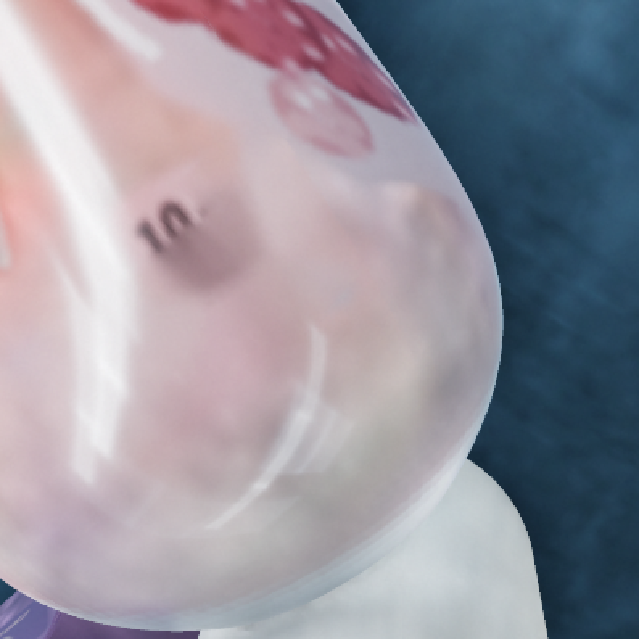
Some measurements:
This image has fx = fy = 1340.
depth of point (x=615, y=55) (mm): 174
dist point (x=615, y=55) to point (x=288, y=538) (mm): 82
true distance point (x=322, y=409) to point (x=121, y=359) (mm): 19
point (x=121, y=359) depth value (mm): 121
